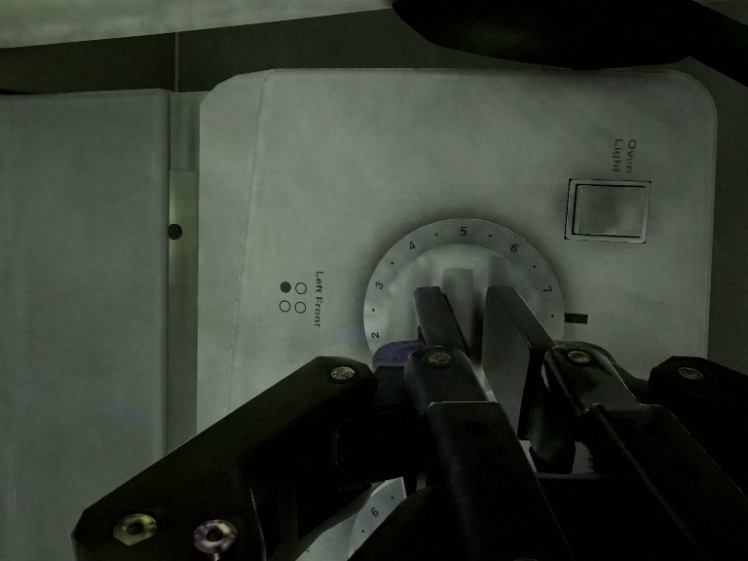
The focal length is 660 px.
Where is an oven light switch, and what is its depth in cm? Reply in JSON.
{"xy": [617, 202], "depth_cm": 17.7}
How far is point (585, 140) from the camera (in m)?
0.180
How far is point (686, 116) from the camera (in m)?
0.174
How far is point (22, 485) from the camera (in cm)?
29.9
